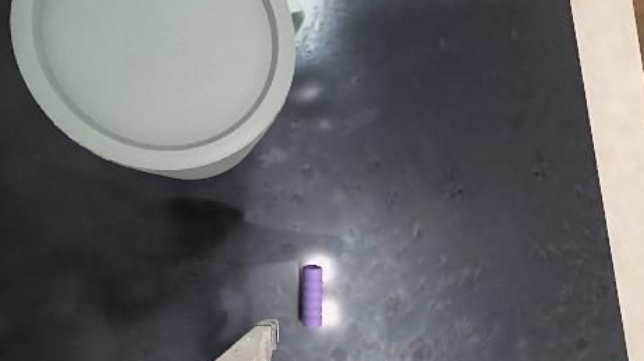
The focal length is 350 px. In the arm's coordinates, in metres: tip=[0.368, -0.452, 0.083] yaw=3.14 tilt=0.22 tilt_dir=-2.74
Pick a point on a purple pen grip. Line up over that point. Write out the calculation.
Purple pen grip: at (314, 301)
Where the gripper would land: (283, 288)
Error right in the picture ≈ 0.017 m
Error up in the picture ≈ -0.006 m
Picture right, in the arm's axes = (cos(yaw), sin(yaw)) = (cos(3.14), sin(3.14)) = (-1.000, 0.002)
Picture up, in the arm's axes = (-sin(yaw), cos(yaw)) = (-0.002, -1.000)
Move = error right × picture right + error up × picture up = 0.017 × (-1.000, 0.002) + (-0.006) × (-0.002, -1.000) = (-0.017, 0.006) m
Target = tip + move = (0.368, -0.452) + (-0.017, 0.006) = (0.351, -0.446) m
Distance to move = √((-0.017)² + 0.006²) = 0.018 m
Lined up already (within 0.02 m)? 0.018 < 0.02, so yes
